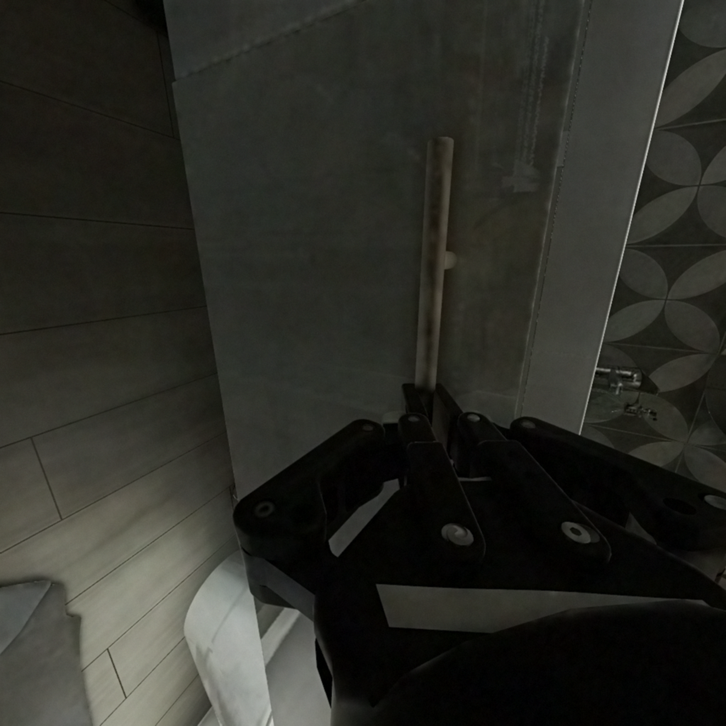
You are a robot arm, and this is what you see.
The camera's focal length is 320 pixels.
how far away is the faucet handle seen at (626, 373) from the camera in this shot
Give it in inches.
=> 27.8 in
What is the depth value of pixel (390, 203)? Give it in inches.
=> 6.5 in
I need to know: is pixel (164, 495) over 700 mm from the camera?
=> yes
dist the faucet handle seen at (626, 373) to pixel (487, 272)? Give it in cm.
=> 77.0 cm
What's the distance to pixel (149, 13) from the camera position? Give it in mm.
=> 644 mm
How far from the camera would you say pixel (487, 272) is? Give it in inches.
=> 6.0 in
